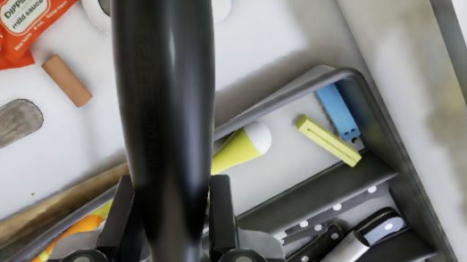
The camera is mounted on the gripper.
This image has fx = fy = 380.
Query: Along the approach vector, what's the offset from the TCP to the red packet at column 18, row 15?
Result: around 7.4 inches
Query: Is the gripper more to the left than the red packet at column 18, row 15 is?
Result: no
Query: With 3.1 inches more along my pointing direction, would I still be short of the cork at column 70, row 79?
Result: yes
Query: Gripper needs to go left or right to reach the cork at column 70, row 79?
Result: left
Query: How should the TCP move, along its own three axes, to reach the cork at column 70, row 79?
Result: left: 3.7 inches / down: 0.6 inches / forward: 7.1 inches
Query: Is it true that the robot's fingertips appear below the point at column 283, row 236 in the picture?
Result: no
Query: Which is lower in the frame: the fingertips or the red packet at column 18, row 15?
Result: the fingertips
